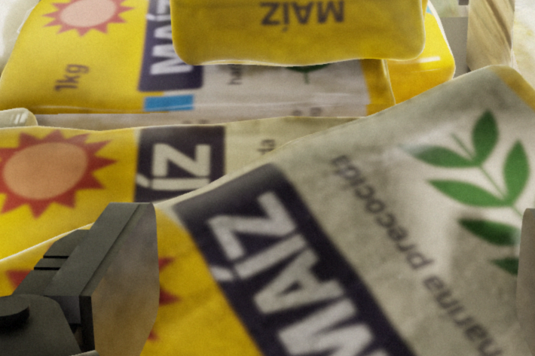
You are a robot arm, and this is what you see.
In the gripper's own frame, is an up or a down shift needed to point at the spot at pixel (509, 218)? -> Move down.
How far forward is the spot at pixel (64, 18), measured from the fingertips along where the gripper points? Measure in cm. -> Roughly 23.4 centimeters.
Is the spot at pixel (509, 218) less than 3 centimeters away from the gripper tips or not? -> No.
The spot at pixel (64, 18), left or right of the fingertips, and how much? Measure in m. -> About 0.120 meters to the left.
